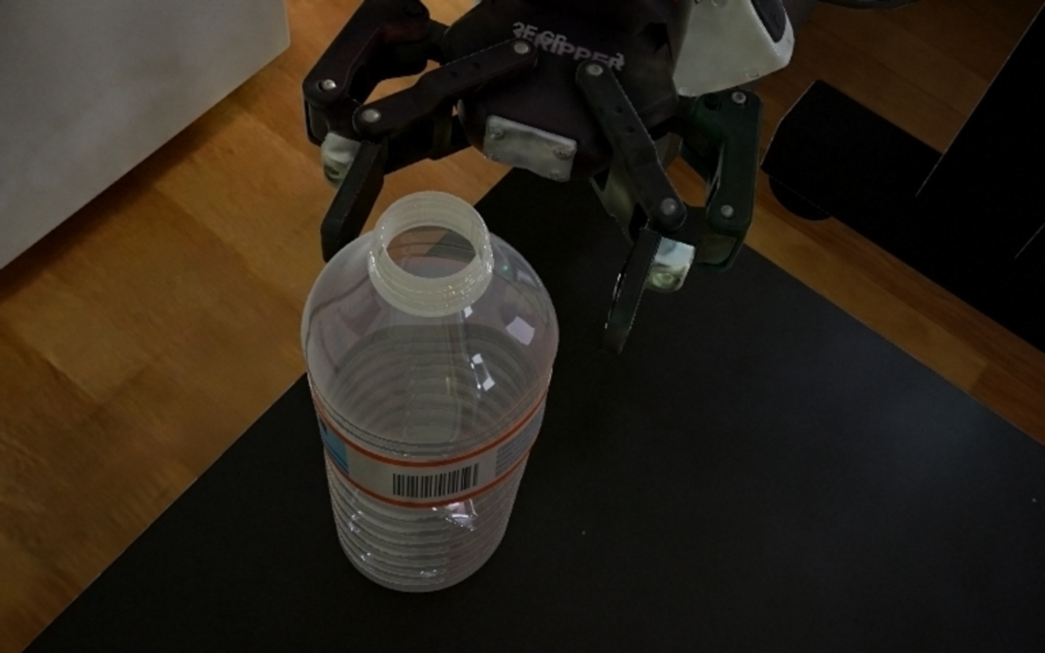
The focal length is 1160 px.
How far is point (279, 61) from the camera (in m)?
1.095
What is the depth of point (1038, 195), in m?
0.848
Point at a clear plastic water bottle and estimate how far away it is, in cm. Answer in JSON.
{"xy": [448, 412], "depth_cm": 28.1}
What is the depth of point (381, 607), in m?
0.416
